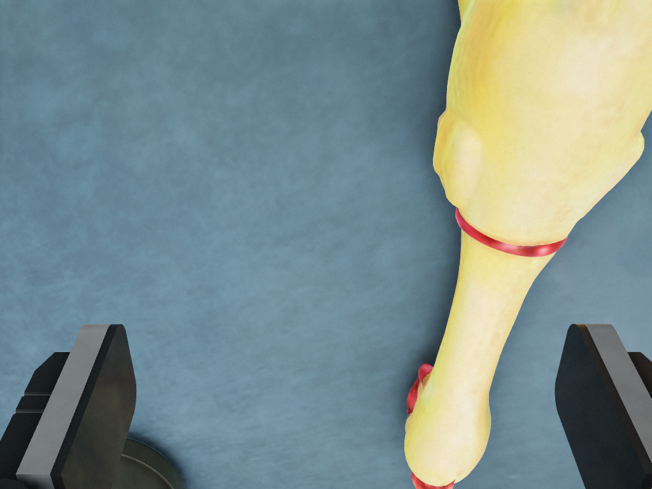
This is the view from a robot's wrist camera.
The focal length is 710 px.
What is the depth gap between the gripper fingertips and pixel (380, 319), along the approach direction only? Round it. Approximately 15 cm.
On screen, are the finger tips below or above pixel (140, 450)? The finger tips appear above pixel (140, 450) in the image.
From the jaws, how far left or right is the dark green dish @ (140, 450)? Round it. 10 cm left to line up with the dark green dish.
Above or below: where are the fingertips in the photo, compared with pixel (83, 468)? The fingertips appear above pixel (83, 468) in the photo.
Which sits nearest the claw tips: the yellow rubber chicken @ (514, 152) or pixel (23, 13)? the yellow rubber chicken
